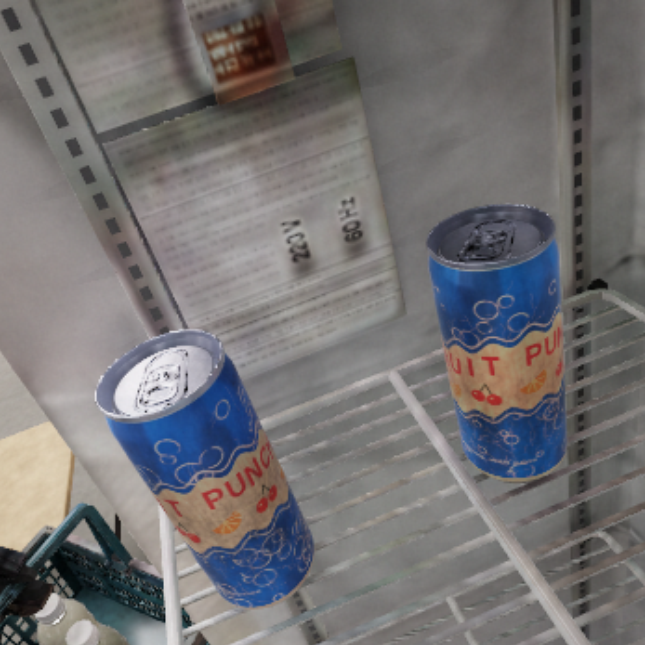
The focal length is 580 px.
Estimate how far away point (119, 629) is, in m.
0.78
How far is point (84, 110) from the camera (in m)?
0.27
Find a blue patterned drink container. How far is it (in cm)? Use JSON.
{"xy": [487, 303], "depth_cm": 23.0}
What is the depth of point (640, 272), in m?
0.41
